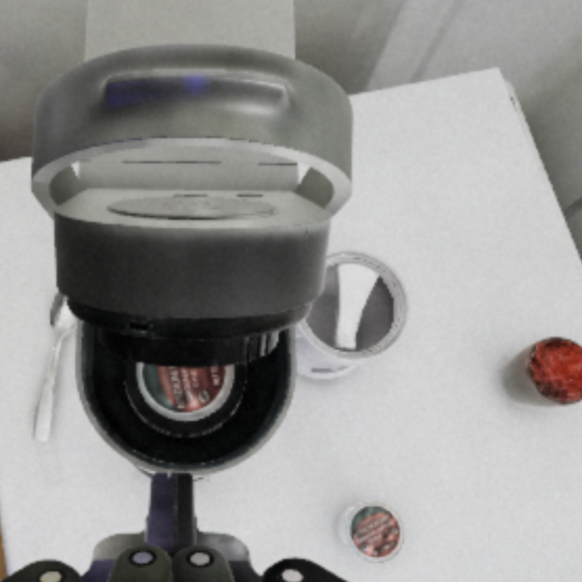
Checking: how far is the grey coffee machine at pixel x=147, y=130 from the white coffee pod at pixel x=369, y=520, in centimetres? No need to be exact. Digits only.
42

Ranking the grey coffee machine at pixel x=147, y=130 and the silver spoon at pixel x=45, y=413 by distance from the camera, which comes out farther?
silver spoon

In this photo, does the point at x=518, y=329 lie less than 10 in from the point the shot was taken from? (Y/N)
N.

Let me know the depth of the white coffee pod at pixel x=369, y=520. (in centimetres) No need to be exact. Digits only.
50

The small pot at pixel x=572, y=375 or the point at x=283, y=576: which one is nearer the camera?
point at x=283, y=576

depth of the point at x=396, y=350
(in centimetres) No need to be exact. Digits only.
60

